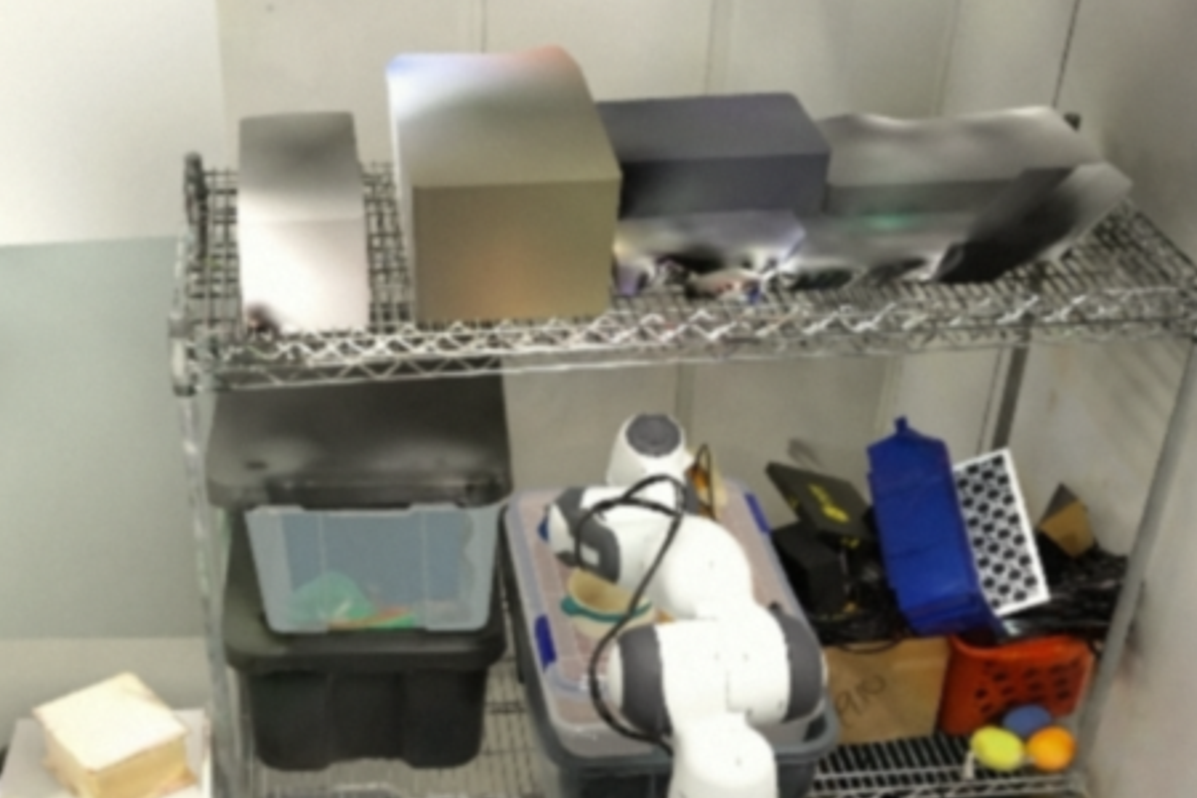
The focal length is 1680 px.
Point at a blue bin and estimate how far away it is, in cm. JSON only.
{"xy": [945, 591], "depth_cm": 251.5}
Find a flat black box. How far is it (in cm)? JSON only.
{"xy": [812, 501], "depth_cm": 279.1}
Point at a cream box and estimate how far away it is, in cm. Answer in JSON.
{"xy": [105, 735], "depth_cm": 244.0}
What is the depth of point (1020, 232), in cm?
209.2
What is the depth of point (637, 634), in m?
1.69
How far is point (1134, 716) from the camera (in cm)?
259.8
